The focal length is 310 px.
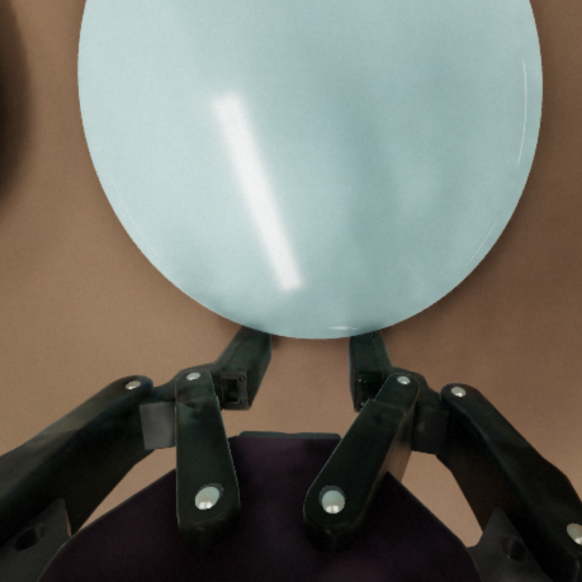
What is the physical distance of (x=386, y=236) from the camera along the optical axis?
123 mm

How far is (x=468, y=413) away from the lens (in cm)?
9.2

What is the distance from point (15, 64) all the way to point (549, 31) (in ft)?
0.68

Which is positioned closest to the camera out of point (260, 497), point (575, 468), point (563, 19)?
point (260, 497)

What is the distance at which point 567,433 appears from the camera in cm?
19.0

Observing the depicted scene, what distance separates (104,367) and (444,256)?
0.660ft

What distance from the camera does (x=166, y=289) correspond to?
17.7cm

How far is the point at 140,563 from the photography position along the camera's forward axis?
6.5cm

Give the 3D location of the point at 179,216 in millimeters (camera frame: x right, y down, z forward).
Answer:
(-42, -30, 132)

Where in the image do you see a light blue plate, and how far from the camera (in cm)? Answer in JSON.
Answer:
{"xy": [401, 72], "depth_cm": 9.7}

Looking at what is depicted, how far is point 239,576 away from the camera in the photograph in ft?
0.20

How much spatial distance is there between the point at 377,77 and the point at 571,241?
0.12 metres

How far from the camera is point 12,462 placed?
89mm

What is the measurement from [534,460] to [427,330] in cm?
9.8

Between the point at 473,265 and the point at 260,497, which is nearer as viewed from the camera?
the point at 260,497

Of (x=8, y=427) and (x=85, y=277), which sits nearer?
(x=85, y=277)

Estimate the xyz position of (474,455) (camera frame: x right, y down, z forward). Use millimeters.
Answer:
(55, 48, 87)

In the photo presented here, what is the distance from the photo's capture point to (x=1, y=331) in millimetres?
204
